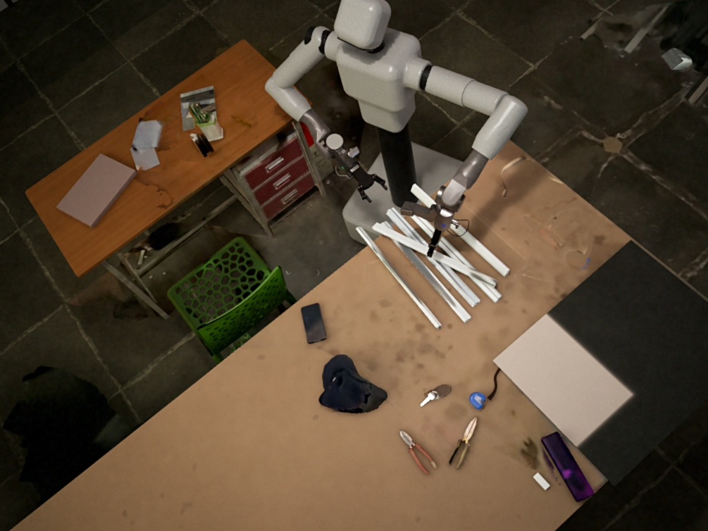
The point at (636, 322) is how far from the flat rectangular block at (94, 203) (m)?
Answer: around 2.14 meters
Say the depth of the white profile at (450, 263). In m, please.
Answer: around 2.34 meters
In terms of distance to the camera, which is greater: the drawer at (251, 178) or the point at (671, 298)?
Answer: the drawer at (251, 178)
